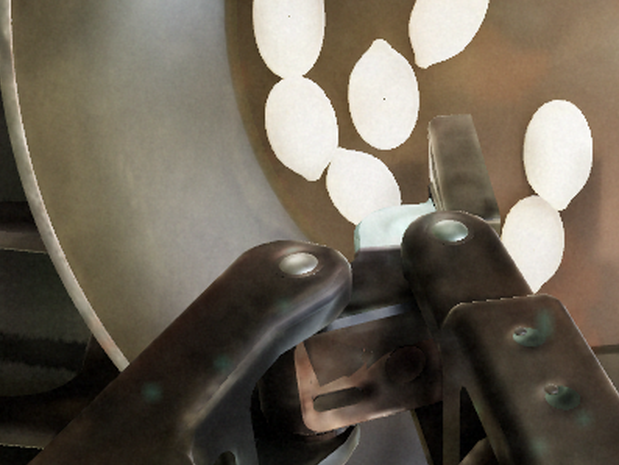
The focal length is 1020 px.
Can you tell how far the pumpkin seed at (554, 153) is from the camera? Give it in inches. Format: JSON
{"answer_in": 7.6}
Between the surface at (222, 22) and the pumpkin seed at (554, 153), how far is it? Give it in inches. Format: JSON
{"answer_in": 2.6}
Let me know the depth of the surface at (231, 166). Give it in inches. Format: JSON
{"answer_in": 7.6}
